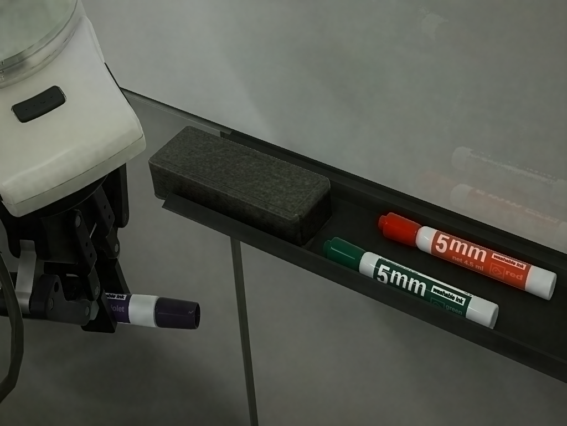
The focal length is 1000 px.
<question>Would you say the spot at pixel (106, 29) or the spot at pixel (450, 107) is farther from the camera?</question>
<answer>The spot at pixel (106, 29).</answer>
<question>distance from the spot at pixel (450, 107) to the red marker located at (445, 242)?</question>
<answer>3.5 inches.</answer>
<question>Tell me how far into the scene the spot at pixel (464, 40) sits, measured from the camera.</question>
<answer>22.8 inches.</answer>
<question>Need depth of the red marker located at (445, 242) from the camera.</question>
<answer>25.4 inches.</answer>
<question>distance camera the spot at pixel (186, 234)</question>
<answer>34.2 inches.</answer>
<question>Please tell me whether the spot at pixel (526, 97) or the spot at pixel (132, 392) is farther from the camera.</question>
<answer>The spot at pixel (132, 392).</answer>
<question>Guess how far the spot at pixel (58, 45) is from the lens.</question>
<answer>16.7 inches.</answer>
